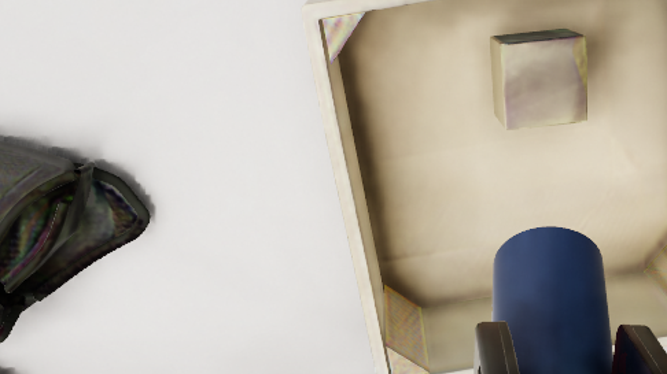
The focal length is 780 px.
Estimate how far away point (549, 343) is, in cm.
17.3
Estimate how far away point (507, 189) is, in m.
0.31
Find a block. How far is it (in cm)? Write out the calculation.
Pixel: (526, 80)
Edges: (536, 31), (543, 127)
Apparent size = sqrt((543 - 536)**2 + (127 - 31)**2) = 96 px
Real size ~ 3.4 cm
Distance from the camera = focal length * real size / apparent size = 780 * 3.4 / 96 = 27.6 cm
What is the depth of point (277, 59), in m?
0.29
